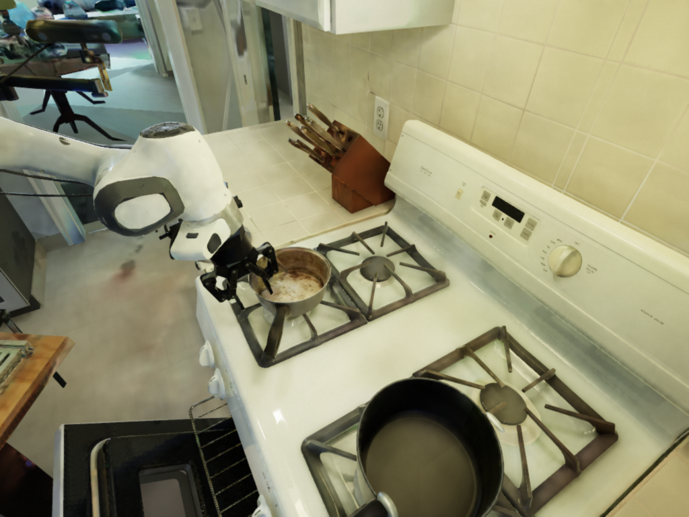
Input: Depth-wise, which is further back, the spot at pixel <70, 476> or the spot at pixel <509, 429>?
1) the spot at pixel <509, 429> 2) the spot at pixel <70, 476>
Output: 2
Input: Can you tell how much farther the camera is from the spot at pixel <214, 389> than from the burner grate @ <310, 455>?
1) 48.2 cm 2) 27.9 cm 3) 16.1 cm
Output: 3
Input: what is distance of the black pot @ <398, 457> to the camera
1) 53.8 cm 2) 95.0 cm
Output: 1
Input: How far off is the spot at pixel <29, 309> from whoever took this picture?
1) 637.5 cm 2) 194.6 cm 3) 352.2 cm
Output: 2
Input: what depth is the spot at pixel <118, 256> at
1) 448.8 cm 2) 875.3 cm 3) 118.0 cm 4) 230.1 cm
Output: 4
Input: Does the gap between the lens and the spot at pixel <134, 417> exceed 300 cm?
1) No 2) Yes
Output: 1
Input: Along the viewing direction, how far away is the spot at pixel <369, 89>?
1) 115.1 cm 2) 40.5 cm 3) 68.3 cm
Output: 1
